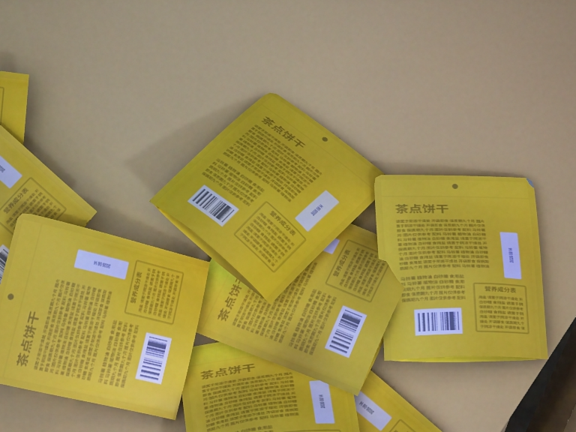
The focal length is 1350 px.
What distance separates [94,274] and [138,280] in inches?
1.60

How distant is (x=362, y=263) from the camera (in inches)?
49.38

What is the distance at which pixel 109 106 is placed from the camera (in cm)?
134.0

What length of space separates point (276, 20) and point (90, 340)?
1.248 ft

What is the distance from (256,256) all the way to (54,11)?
351 millimetres

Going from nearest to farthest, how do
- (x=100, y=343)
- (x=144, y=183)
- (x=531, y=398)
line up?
(x=100, y=343) → (x=144, y=183) → (x=531, y=398)

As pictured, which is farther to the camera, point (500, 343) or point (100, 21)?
point (100, 21)

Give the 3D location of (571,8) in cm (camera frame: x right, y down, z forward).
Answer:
(28.6, -20.9, 136.0)

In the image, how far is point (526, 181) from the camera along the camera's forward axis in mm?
1300

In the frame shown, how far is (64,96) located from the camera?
1344 millimetres

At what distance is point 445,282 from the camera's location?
1.238 metres

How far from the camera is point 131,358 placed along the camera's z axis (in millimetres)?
1222

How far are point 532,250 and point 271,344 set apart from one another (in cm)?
26.1

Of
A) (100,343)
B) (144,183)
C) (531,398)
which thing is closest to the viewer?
(100,343)

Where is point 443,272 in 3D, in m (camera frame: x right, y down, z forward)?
(0.143, 0.052, 1.242)

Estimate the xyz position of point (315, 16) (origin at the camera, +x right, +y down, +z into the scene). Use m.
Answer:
(0.028, -0.201, 1.364)

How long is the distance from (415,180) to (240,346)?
0.756 ft

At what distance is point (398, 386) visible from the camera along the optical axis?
125.0cm

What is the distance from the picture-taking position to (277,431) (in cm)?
118.1

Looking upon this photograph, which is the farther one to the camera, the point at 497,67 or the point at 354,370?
the point at 497,67

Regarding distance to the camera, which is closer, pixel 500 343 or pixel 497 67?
pixel 500 343

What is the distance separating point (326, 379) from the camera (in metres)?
1.224

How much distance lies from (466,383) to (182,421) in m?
0.264
